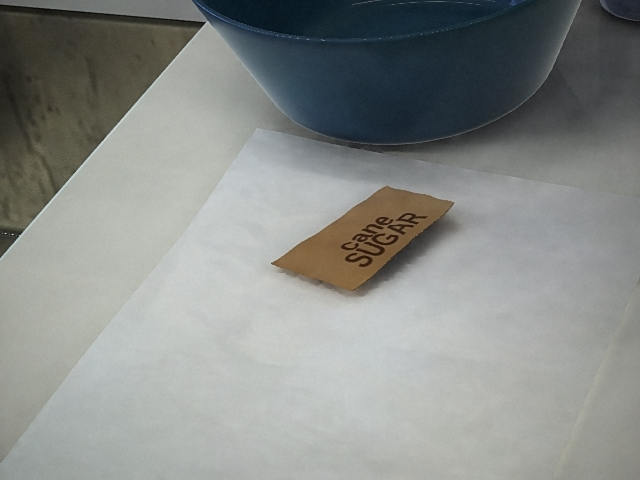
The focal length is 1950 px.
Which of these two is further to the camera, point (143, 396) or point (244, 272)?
point (244, 272)

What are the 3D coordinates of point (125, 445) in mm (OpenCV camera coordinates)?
(-64, 68, 645)

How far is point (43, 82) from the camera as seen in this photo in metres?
0.994

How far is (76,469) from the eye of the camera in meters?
0.639

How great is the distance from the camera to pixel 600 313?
0.668 metres

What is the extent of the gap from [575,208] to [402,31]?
160mm

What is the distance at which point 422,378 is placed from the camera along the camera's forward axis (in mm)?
653

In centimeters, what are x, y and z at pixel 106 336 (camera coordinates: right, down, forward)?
(-7.6, 3.4, 69.8)

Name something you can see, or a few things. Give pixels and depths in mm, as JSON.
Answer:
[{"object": "sugar packet", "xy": [327, 250], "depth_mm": 713}]

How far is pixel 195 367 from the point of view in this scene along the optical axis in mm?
676

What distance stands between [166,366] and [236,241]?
0.245 ft

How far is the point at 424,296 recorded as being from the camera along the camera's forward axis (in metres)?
0.689

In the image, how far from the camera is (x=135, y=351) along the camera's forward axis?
0.687 m

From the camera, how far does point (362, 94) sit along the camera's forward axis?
2.431 ft

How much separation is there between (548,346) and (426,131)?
5.32 inches

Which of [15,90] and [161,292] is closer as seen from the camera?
[161,292]

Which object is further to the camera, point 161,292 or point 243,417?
point 161,292

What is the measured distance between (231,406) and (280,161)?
145mm
